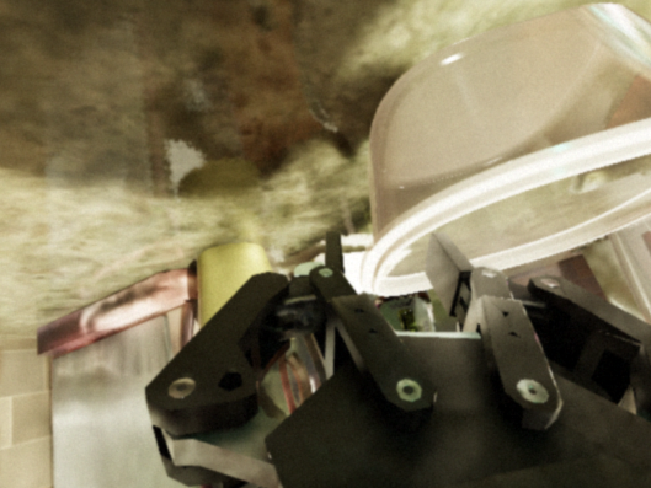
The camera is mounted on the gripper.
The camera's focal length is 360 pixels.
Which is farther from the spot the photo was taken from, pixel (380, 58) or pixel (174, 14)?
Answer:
Pixel (380, 58) is the farther one.
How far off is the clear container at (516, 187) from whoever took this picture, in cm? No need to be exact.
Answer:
The depth is 12 centimetres.
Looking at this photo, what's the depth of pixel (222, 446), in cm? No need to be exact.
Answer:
That's 7 centimetres.
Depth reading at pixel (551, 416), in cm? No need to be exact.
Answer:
Its depth is about 7 centimetres.
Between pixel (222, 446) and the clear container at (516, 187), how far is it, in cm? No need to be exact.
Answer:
Just about 11 centimetres.
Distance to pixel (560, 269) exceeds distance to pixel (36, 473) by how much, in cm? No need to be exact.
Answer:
About 67 centimetres further away.
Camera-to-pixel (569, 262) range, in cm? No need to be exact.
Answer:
About 104 centimetres.
